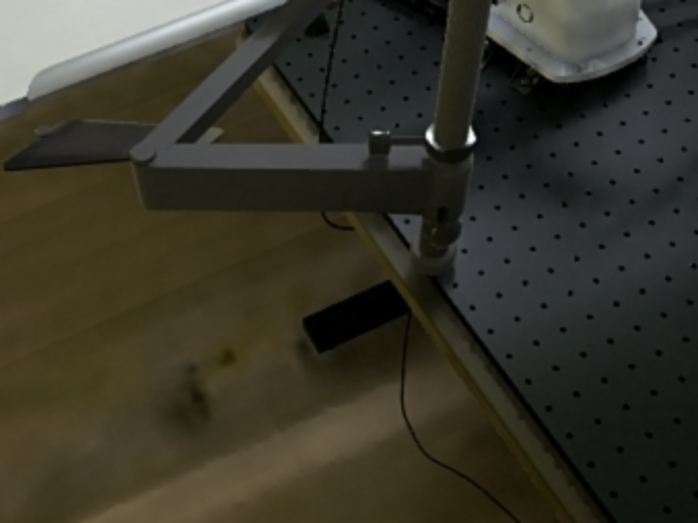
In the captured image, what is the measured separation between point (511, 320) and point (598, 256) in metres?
0.12

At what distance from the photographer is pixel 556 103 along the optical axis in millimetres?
1134

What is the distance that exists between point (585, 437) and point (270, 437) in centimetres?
89.9

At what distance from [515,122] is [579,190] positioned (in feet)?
0.36

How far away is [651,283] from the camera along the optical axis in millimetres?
1003

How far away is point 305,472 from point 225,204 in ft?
2.91

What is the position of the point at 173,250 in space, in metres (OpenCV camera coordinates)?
(-0.353, -0.023, 1.945)

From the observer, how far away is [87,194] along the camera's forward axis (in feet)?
6.63

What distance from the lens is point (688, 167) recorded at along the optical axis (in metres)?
1.08

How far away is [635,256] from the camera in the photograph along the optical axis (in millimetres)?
1020

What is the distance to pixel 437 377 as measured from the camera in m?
1.80

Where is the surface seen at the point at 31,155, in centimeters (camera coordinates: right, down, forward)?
(-35.6, -11.9, 105.9)

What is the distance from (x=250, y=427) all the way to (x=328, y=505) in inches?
7.61

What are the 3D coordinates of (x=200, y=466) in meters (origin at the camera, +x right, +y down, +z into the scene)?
(-0.259, 0.355, 1.694)

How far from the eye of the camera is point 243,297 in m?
1.89

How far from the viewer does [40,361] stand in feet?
5.89

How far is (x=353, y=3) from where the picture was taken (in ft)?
4.04

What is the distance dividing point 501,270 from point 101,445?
0.97 metres
